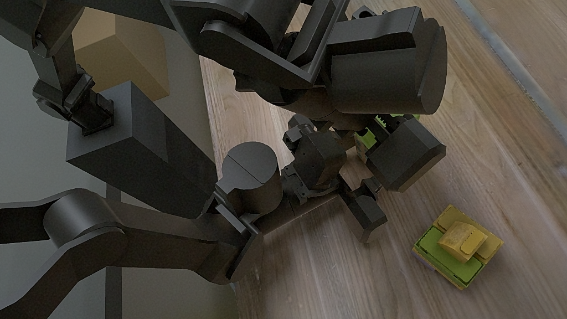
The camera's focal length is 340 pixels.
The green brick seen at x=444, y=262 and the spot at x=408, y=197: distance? Approx. 10.9 cm.
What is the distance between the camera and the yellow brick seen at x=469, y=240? Approx. 34.0 cm.
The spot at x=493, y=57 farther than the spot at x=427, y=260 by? Approx. 12.4 cm.
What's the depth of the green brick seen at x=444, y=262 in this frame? Approx. 36.3 cm.
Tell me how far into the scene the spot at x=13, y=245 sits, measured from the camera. Approx. 104.9 cm.
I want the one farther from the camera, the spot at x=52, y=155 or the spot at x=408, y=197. The spot at x=52, y=155.
